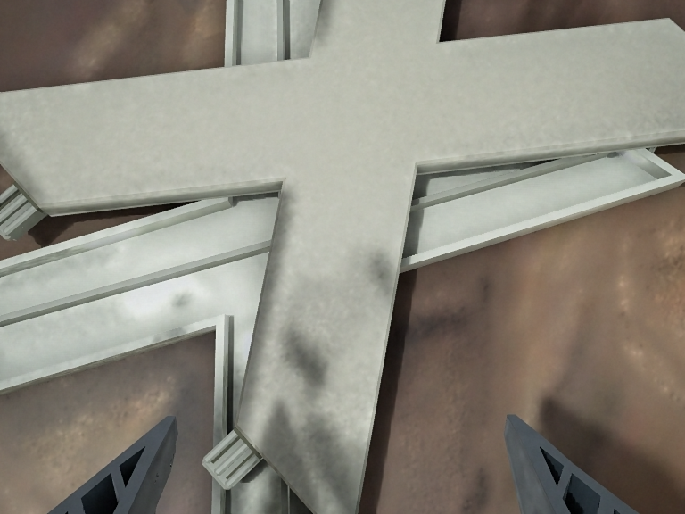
Estimate depth: point (389, 96). Use mm. Digits only.
204
Estimate depth: point (237, 423). Use mm. Digits only.
187
Estimate depth: point (647, 187). Use mm. Digits only.
208
Estimate depth: point (420, 143). Use mm. Digits only.
201
